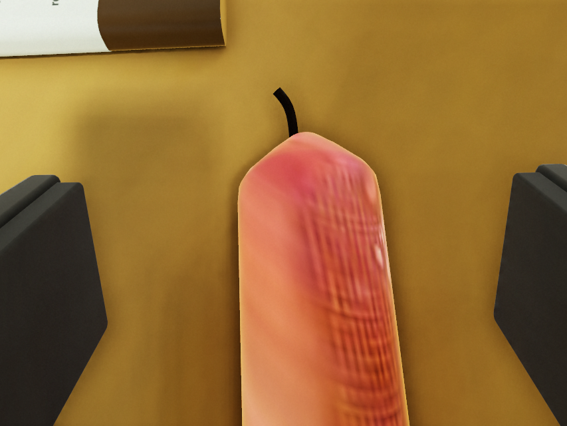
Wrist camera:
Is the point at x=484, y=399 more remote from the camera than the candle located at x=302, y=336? yes
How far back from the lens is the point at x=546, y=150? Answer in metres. 0.115m
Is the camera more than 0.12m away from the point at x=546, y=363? no
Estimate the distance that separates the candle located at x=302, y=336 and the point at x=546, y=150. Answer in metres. 0.074m
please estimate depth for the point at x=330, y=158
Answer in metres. 0.087m
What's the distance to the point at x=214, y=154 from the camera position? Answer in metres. 0.117m
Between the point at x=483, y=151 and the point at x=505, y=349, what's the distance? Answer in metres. 0.042m
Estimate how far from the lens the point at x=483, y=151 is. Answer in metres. 0.115m
